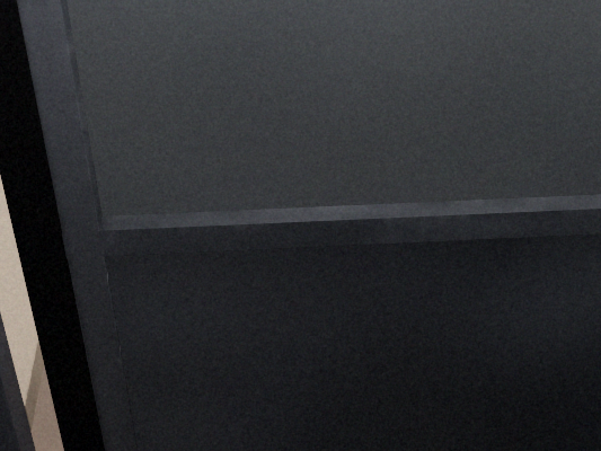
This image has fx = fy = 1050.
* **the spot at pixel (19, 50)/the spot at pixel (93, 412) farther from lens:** spot at pixel (93, 412)
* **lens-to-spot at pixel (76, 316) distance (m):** 0.647
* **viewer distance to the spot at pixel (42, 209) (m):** 0.599
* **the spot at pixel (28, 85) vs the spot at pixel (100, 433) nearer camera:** spot at pixel (28, 85)
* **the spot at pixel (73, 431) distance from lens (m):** 0.708
